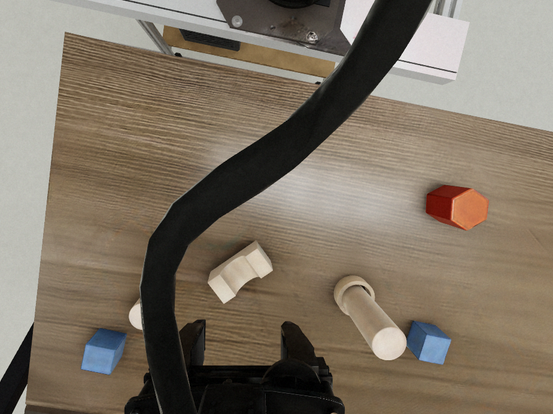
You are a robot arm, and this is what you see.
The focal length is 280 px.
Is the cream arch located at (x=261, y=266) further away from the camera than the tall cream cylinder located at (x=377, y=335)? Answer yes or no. Yes
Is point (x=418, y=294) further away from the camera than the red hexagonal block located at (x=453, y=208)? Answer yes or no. Yes
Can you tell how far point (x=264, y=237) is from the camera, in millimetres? 312 mm
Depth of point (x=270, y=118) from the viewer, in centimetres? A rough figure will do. 29 cm
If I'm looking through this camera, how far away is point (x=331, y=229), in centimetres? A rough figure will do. 32 cm
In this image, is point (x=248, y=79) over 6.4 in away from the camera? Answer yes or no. Yes
